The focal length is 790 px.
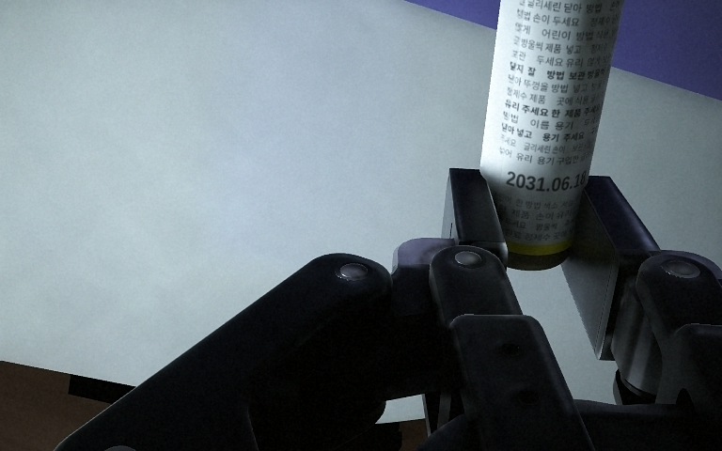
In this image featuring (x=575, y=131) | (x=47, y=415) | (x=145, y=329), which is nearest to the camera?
(x=575, y=131)

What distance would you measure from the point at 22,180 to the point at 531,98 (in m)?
0.216

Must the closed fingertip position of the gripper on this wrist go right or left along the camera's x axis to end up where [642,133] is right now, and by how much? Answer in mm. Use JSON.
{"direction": "right", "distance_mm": 62}

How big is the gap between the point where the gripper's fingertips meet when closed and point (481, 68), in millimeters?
100

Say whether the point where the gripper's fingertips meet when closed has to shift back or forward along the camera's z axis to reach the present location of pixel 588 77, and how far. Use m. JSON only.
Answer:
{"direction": "back", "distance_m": 0.028}

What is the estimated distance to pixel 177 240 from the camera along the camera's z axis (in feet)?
1.011

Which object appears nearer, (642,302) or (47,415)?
(642,302)

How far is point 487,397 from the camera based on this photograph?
8.9 cm

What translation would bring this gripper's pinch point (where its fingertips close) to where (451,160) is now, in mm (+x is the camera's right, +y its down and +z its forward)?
(-3, -21, 110)

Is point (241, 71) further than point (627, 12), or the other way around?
point (241, 71)

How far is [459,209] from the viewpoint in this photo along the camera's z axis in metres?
0.147

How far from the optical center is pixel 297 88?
265 mm

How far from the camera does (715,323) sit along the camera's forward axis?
0.363 feet

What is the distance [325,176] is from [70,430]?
1.435 m

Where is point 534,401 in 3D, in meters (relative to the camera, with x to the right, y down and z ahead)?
(0.020, 0.020, 0.089)

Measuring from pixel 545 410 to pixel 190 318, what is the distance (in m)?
0.265

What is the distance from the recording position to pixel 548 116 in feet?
0.478

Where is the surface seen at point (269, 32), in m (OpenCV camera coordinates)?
(-0.029, -0.062, 0.253)

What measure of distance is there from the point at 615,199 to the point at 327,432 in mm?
73

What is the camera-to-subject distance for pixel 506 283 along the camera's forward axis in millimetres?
119

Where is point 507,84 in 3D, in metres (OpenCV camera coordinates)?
(0.027, -0.026, 0.147)

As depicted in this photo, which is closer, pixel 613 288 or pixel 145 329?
pixel 613 288

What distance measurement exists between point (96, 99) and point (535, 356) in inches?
8.48

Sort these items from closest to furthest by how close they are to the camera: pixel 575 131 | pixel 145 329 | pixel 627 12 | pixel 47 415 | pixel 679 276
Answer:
pixel 679 276 → pixel 575 131 → pixel 627 12 → pixel 145 329 → pixel 47 415

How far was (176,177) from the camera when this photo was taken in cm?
28.9

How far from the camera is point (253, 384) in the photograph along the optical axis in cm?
9.7

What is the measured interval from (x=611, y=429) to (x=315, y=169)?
0.663 feet
